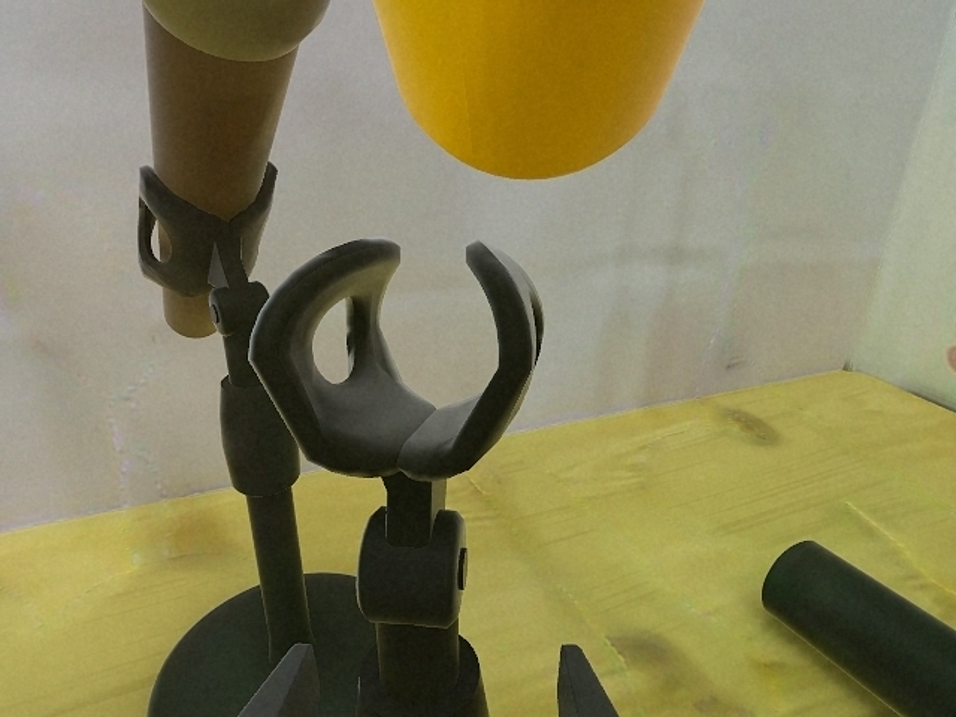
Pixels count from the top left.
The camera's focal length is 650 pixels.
> What left/right and up/down correction puts the point at 268,118 dead ahead of the jaws? Answer in a sentence.
Move 4.5 cm to the left and 8.2 cm up to align with the point at 268,118.
> Which way should the end effector shift to line up with the black microphone at 880,631, left or right? Tell me briefly.
Hmm, right.
> Please estimate how far the point at 268,118 lies ahead of the gripper tips along its pointing axis. Tell me briefly.
About 9.2 cm along the axis.
> need to line the fingers up with the point at 298,631, which way, left or right? Tell me briefly.
Left, as far as I can tell.
> How deep is the black microphone at 880,631 relative to the fingertips, in the gripper's pointing direction? Tell me briefly.
Approx. 9.2 cm.
> Where's the point at 256,32 relative to you, gripper frame, all three ways? Reply in plain English.
3.6 cm to the left, 10.2 cm up and 6.5 cm forward in the gripper frame.
